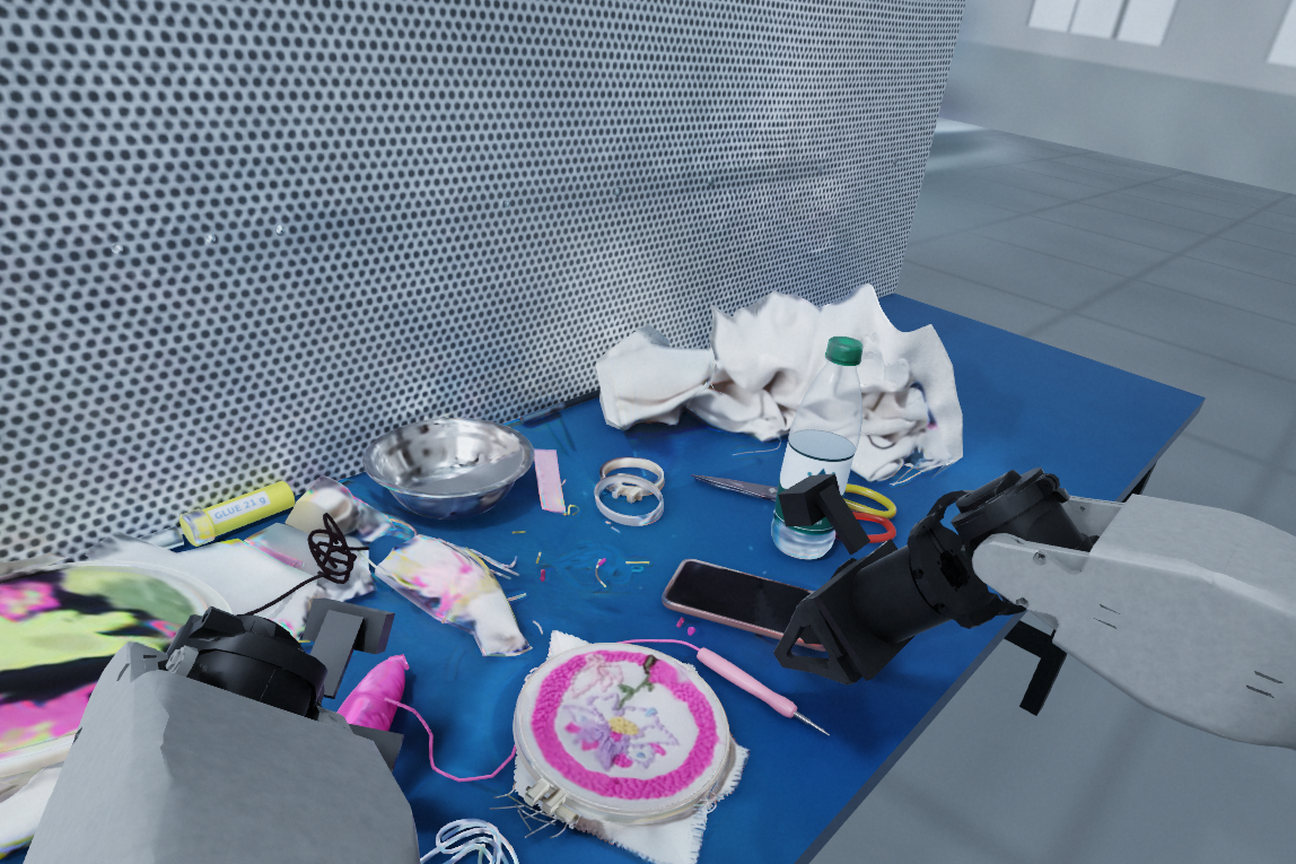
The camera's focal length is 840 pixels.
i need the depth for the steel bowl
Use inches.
Approx. 35.6in

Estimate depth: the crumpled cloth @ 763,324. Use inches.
Approx. 41.2in

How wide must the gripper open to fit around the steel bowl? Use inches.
Approx. 6.1in

